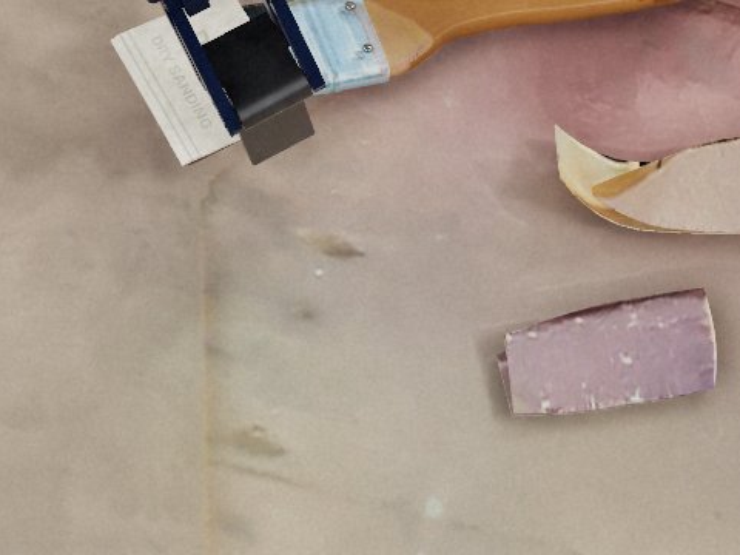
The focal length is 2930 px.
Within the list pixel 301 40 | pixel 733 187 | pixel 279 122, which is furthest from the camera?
pixel 733 187

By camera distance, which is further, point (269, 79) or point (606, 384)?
point (606, 384)

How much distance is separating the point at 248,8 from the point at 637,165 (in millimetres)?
139

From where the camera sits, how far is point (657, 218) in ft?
3.099

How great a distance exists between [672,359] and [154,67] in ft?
0.613

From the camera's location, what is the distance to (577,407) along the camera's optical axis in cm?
90.6

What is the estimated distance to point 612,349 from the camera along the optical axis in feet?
3.012

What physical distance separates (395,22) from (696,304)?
0.141 metres

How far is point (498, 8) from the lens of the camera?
98.5cm

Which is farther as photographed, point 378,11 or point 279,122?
point 378,11

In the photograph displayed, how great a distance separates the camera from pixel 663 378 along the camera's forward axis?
3.002 ft

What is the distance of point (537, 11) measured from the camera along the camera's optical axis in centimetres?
98.7

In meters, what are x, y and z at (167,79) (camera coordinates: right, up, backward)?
(-0.064, 0.062, -0.918)

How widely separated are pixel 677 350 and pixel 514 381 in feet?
0.183

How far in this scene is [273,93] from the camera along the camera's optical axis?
840 mm

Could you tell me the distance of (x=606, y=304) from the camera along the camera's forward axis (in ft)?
3.042

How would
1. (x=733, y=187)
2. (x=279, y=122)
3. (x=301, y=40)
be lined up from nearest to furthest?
1. (x=301, y=40)
2. (x=279, y=122)
3. (x=733, y=187)

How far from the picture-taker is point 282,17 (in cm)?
83.1

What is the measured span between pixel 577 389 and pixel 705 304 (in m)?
0.055

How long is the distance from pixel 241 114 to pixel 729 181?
19.4 cm

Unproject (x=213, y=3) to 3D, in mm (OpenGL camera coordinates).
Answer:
(-50, 87, -931)

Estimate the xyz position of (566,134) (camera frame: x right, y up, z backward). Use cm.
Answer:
(6.4, 4.7, -95.6)

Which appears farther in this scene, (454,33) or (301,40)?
(454,33)
